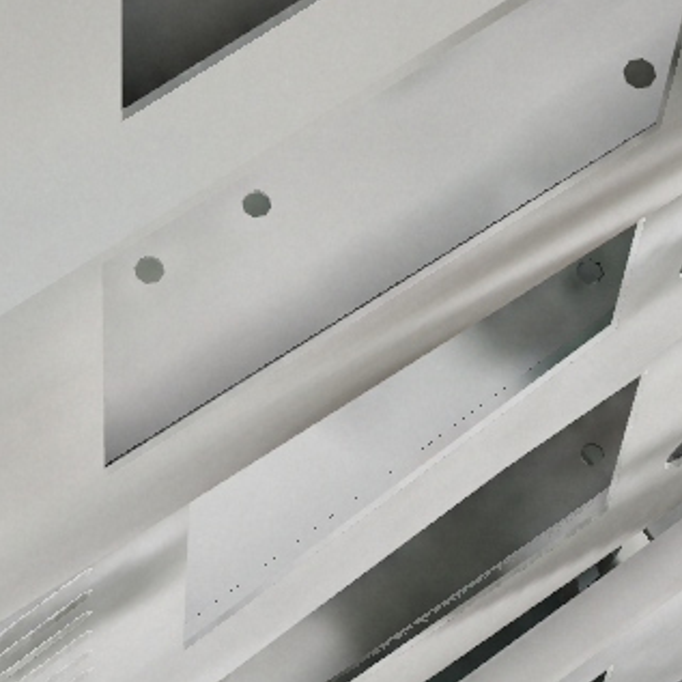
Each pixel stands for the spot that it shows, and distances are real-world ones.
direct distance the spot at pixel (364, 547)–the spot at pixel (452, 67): 103 millimeters.
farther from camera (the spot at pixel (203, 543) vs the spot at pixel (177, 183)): The spot at pixel (203, 543).
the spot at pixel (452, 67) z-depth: 590 millimeters.
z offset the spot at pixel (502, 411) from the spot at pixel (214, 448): 111 millimeters.
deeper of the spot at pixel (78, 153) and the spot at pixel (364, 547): The spot at pixel (364, 547).
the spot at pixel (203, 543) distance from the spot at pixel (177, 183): 233 millimeters.
